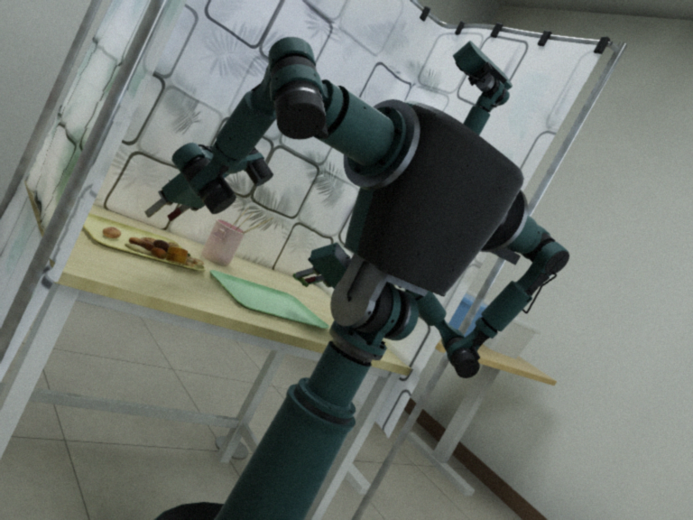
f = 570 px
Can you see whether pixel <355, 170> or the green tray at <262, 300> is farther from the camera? the green tray at <262, 300>
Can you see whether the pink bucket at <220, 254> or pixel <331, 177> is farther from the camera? pixel <331, 177>
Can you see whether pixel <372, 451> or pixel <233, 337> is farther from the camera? pixel <372, 451>
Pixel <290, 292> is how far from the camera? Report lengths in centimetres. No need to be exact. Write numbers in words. one hundred seventy-eight centimetres
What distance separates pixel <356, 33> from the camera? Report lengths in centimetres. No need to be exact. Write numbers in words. one hundred eighty-two centimetres
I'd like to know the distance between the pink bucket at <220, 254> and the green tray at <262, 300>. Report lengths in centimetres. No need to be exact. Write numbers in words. twenty-one centimetres
